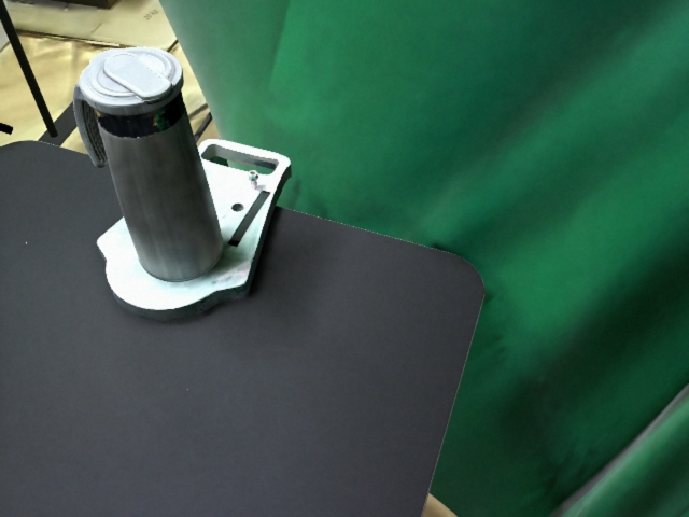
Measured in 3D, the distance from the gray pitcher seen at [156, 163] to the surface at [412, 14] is 26.7cm.
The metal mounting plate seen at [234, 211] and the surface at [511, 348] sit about 37.8cm from each other.
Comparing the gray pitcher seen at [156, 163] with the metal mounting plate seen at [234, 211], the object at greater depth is the metal mounting plate.
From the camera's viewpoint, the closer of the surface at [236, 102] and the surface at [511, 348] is the surface at [511, 348].
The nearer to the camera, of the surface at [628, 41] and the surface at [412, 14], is the surface at [628, 41].
